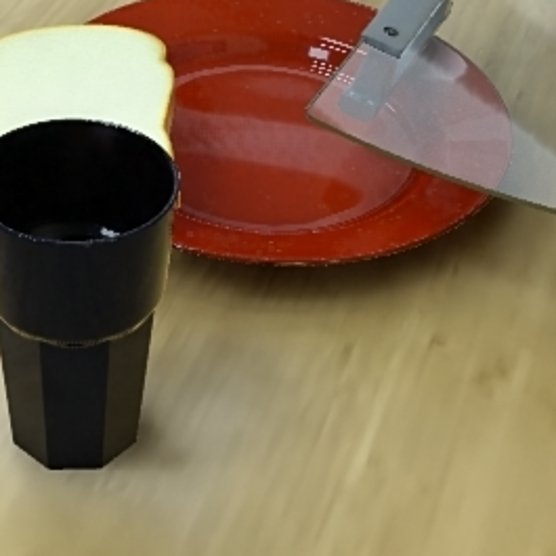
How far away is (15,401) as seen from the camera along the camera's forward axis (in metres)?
0.570

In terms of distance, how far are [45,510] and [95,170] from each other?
136 mm

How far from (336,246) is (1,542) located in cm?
21.6

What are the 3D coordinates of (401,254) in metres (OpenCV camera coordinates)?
(0.061, -0.012, 0.709)

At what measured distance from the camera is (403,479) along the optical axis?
59.7 centimetres

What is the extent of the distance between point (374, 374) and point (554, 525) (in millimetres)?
105

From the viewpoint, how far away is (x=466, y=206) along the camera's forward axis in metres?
0.704

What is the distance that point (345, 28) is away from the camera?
0.836 metres

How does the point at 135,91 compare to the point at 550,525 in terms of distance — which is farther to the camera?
the point at 135,91

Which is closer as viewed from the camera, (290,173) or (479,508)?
(479,508)

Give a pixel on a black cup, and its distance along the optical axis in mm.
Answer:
[43,252], 495 mm

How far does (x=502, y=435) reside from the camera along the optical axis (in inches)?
24.46

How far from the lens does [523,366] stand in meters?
0.655

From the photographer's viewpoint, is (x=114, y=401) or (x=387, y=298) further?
(x=387, y=298)

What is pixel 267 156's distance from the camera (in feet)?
2.488

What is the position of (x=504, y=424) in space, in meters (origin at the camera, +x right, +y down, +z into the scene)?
(0.097, 0.063, 0.626)

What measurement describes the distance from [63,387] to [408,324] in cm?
18.8

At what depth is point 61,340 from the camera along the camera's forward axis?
52.6cm
